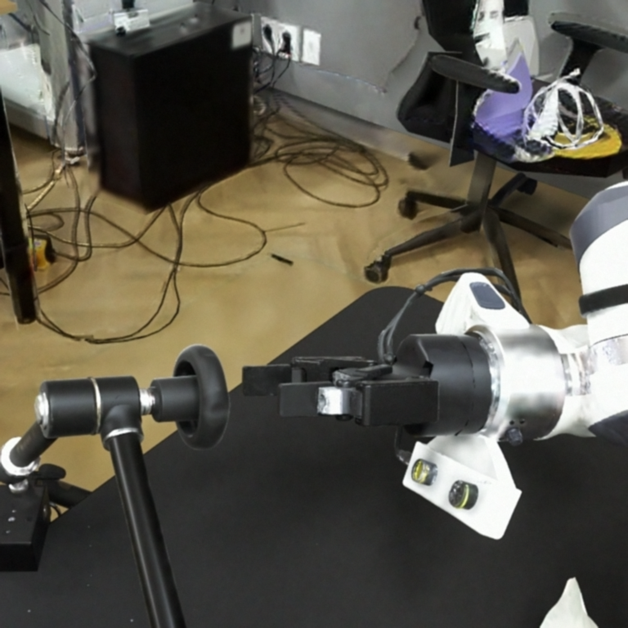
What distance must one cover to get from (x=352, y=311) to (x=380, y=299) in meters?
0.045

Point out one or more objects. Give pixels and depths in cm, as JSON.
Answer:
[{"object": "black round knob", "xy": [195, 422], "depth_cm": 62.7}]

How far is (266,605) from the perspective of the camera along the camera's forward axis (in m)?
0.719

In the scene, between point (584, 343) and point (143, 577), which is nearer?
point (143, 577)

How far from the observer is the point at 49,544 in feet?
2.488

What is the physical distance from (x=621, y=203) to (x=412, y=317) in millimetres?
474

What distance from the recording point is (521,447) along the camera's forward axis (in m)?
0.883

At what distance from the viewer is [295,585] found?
28.97 inches

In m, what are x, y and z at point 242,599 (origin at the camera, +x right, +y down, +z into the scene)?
(-0.058, 0.233, 0.722)

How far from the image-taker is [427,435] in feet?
2.101

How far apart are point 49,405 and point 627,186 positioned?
0.409 meters

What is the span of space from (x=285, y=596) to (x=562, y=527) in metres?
0.262

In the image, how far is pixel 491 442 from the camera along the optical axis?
645 millimetres

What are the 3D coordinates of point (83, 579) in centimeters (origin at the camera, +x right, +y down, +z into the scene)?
(-19.0, 21.9, 73.1)

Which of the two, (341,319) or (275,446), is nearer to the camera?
(275,446)

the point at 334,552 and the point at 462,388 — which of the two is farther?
the point at 334,552

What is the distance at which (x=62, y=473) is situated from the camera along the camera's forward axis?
2.526 feet

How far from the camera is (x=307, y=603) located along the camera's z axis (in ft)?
2.370
